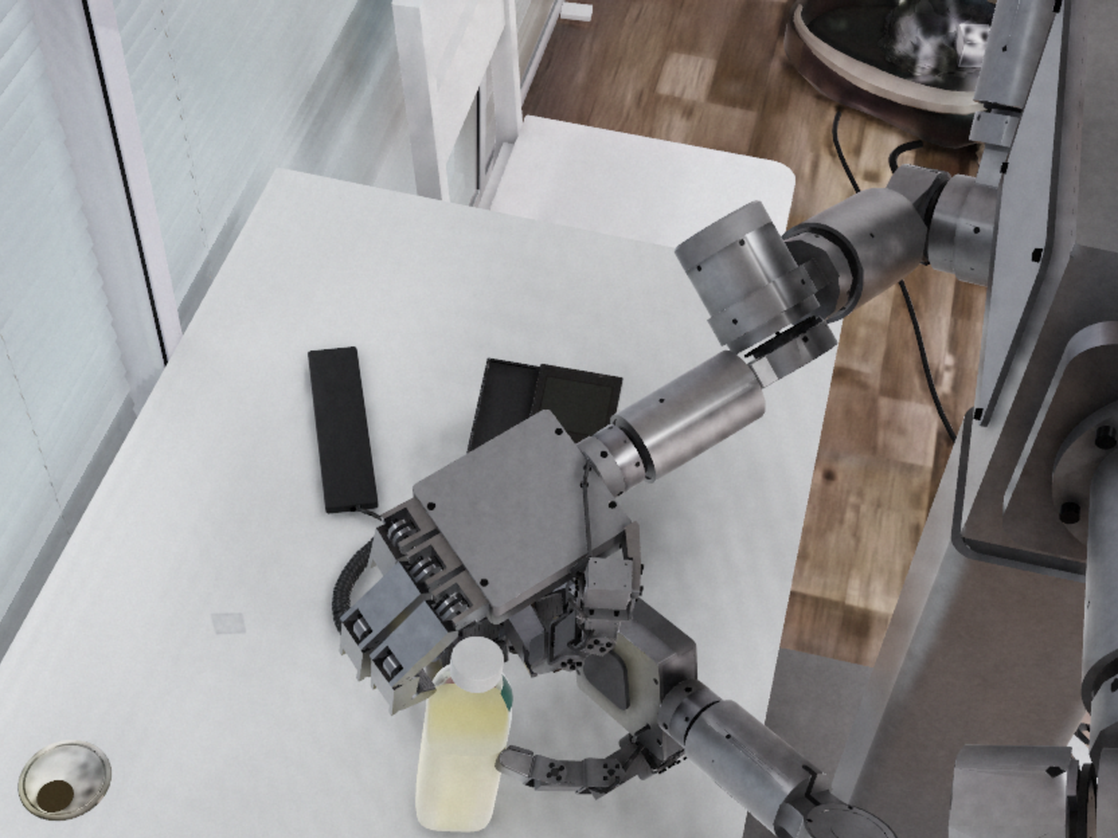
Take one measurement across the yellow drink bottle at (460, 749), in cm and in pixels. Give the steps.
Real size ≈ 5.9 cm
Edge pixels: (420, 745), (498, 754)
Apparent size = √((498 − 420)² + (754 − 745)²) = 79 px
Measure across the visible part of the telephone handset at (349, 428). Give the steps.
Real size ≈ 4.6 cm
Edge pixels: (317, 433), (368, 426)
Apparent size = √((368 − 317)² + (433 − 426)²) = 51 px
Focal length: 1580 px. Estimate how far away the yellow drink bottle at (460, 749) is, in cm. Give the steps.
Depth = focal length × real size ÷ apparent size = 1580 × 5.9 ÷ 79 = 118.0 cm
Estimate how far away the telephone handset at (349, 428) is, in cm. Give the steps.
Depth = focal length × real size ÷ apparent size = 1580 × 4.6 ÷ 51 = 142.5 cm
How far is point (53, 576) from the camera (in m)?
1.320
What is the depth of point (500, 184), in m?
2.138
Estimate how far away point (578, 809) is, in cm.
122.1
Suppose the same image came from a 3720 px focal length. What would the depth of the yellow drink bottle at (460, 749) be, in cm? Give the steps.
Depth = focal length × real size ÷ apparent size = 3720 × 5.9 ÷ 79 = 277.8 cm
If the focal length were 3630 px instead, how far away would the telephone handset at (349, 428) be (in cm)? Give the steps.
Depth = focal length × real size ÷ apparent size = 3630 × 4.6 ÷ 51 = 327.4 cm
